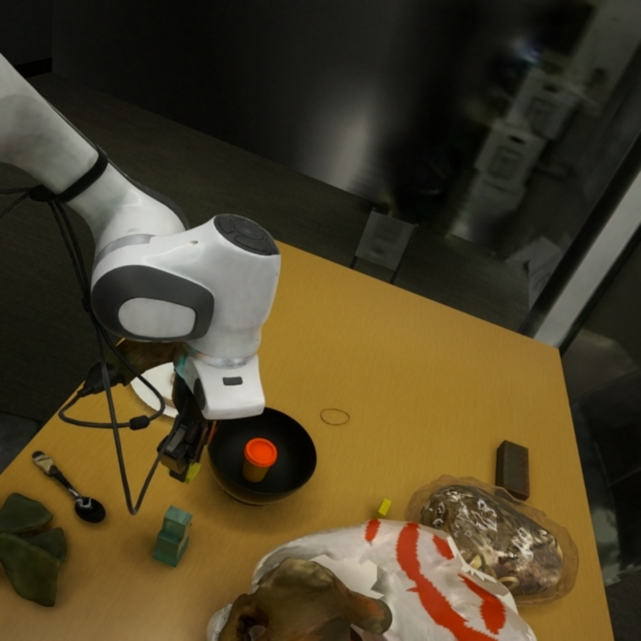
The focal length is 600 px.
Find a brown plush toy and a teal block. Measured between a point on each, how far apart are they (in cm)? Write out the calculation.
Brown plush toy: pixel (323, 613), depth ≈ 68.3 cm
Teal block: pixel (177, 517), depth ≈ 75.9 cm
Difference across the image ≈ 20.2 cm
Depth difference = 75.9 − 68.3 = 7.6 cm
Straight-line distance = √(difference across the image² + depth difference²) = √(20.2² + 7.6²) = 21.6 cm
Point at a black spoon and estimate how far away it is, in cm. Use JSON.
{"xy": [84, 504], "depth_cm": 82.5}
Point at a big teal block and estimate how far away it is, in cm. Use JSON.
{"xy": [169, 546], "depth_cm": 77.0}
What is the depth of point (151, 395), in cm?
100.3
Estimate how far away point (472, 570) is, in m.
0.811
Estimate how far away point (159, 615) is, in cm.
74.1
